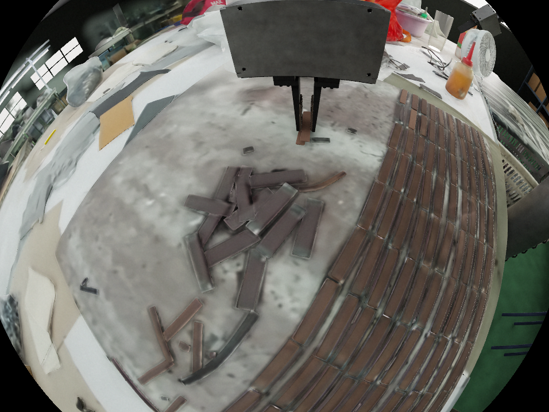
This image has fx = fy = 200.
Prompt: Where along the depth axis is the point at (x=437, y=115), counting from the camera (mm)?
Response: That's 281 mm.

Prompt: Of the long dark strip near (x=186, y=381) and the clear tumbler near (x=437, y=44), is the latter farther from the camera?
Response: Yes.

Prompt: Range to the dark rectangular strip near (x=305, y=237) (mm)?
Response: Looks like 205 mm.

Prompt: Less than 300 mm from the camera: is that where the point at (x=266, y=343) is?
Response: Yes.

